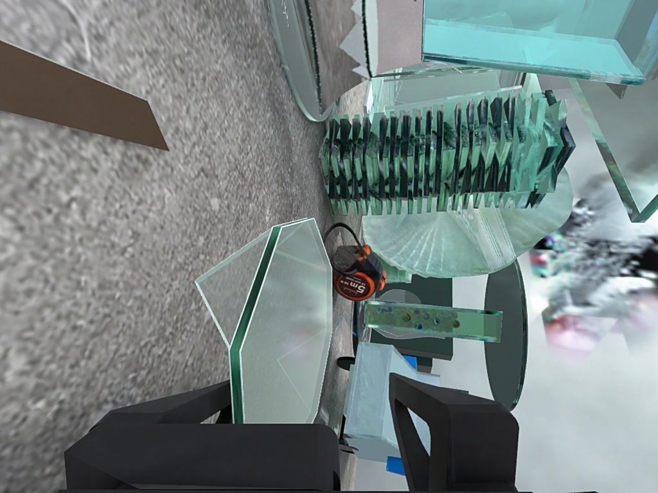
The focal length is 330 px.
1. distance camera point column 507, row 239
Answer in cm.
About 48.3 cm.
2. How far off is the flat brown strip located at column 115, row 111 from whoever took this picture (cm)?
About 11.6 cm from the camera.
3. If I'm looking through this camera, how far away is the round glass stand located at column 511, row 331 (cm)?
Somewhere near 52.8 cm.
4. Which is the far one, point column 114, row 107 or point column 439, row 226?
It would be point column 439, row 226.
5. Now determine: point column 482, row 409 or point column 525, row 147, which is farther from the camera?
It's point column 525, row 147.
